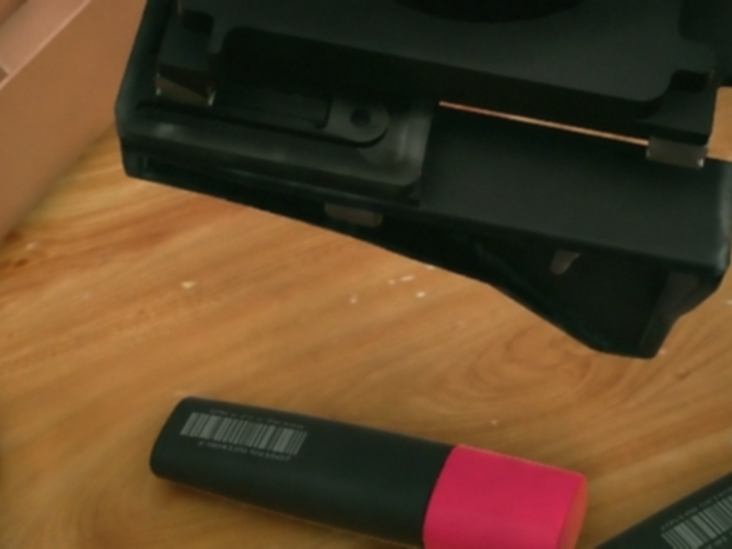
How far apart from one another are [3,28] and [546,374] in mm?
233

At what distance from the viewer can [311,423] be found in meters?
0.474

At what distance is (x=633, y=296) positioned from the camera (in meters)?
0.369

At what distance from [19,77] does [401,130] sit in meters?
0.253

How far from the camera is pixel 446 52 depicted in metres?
0.300

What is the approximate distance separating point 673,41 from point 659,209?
29 mm

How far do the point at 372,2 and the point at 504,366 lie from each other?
0.213 metres

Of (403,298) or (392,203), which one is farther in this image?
(403,298)

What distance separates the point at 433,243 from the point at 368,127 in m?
0.042

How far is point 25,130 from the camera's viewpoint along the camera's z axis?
0.555 metres

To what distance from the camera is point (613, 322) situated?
0.381 meters

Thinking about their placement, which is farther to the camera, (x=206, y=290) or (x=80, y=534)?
(x=206, y=290)

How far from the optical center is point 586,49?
0.990ft

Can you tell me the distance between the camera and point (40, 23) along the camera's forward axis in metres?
0.628

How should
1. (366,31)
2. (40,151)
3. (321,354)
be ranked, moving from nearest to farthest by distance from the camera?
(366,31) → (321,354) → (40,151)

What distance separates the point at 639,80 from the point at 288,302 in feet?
0.791

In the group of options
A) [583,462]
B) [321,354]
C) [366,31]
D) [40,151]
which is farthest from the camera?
[40,151]

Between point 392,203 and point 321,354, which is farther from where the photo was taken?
point 321,354

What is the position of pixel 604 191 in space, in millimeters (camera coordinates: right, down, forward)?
(39, -14, 318)

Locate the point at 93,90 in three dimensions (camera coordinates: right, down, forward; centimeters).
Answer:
(-8.0, -5.4, 57.8)

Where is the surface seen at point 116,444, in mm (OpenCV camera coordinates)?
(-64, 44, 500)

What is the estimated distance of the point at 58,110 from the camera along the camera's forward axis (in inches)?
22.27

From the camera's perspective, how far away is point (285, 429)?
1.552 ft
